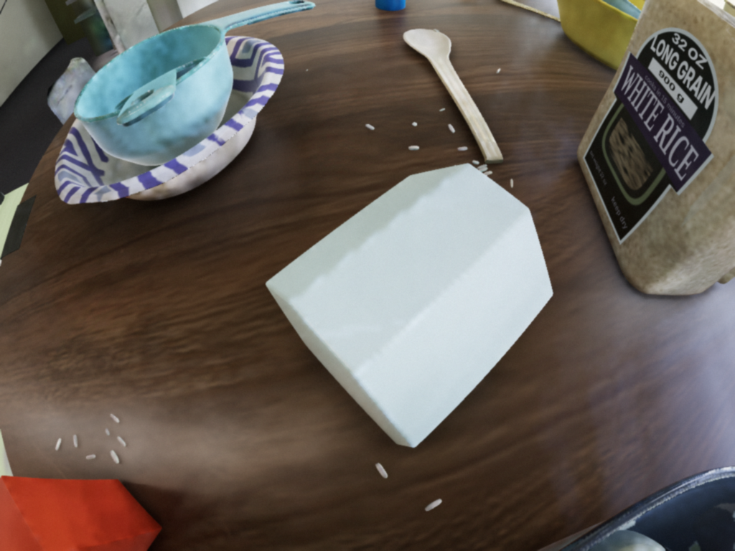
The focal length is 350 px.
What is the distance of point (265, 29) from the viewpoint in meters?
0.26

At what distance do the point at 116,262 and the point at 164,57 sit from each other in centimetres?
13.5

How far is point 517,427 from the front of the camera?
114 millimetres

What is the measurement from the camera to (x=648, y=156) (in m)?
0.11

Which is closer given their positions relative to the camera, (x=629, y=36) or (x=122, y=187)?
(x=122, y=187)

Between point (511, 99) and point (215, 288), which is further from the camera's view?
point (511, 99)

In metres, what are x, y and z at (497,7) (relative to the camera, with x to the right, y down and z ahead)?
(0.140, -0.288, 0.285)

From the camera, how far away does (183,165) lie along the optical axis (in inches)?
5.05

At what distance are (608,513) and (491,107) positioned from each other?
0.22 m

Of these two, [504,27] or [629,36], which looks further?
[504,27]

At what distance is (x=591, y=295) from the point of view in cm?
13.6

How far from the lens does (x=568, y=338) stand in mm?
128

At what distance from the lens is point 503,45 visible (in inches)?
9.36

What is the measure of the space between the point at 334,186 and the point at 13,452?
22.8 cm

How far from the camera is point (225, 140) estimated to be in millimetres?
134

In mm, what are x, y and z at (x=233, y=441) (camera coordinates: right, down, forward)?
(-49, 61, 114)

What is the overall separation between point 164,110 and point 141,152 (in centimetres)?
2.8
